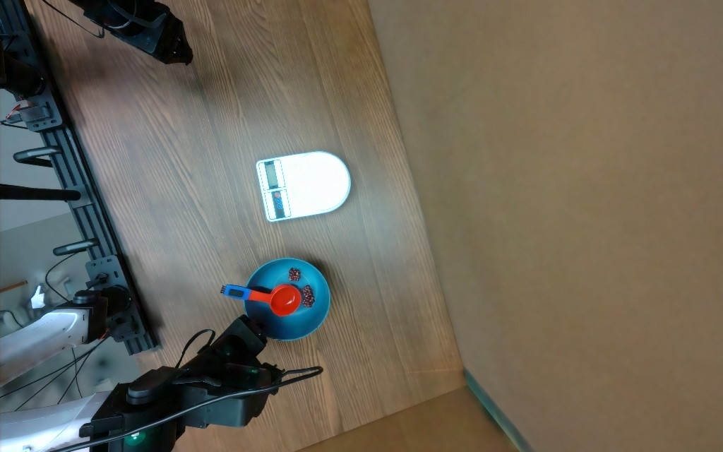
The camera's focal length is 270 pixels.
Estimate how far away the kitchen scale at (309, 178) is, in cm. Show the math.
Actual size ≈ 22.3 cm
Opposite edges: (261, 191), (350, 176)
Size in pixels = sqrt((350 - 261)^2 + (191 - 176)^2) = 90 px
Depth = focal length * actual size / size in pixels = 270 * 22.3 / 90 = 66.9 cm
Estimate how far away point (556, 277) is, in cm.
33.5
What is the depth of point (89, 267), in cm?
61.2
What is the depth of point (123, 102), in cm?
63.1
